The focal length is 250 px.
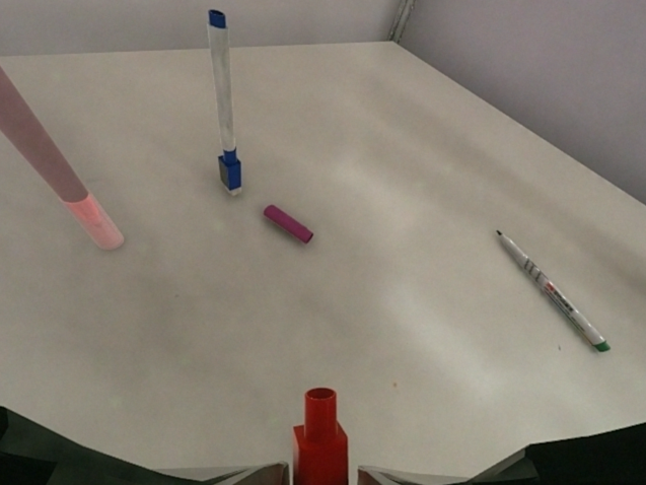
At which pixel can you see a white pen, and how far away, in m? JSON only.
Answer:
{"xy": [221, 94], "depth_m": 0.148}

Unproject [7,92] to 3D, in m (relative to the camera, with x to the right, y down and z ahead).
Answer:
(-0.108, -0.051, 0.093)

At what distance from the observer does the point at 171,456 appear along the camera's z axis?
0.113 m

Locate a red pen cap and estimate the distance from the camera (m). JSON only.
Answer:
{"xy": [319, 449], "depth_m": 0.059}

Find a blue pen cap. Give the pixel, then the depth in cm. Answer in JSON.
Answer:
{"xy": [232, 162], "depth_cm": 18.6}

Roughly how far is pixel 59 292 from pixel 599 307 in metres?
0.442

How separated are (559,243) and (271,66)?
0.442 m

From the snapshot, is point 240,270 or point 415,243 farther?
point 415,243

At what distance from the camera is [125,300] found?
147 mm

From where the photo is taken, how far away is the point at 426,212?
0.259 m

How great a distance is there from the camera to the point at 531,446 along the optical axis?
11mm

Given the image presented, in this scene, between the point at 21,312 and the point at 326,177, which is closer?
the point at 21,312

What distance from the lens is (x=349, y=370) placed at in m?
0.150

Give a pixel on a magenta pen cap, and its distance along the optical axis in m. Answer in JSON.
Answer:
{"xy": [286, 220], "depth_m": 0.194}

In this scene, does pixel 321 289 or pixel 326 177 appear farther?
pixel 326 177

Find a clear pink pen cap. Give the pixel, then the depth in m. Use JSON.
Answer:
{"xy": [99, 230], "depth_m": 0.148}

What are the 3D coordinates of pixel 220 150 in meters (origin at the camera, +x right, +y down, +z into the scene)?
(-0.093, -0.084, 0.239)

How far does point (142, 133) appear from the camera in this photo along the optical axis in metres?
0.228

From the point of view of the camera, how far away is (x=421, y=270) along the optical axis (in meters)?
0.211

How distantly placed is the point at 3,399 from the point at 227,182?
0.514ft

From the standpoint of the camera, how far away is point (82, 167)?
19.3cm

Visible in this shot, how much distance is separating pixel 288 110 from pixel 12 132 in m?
0.251
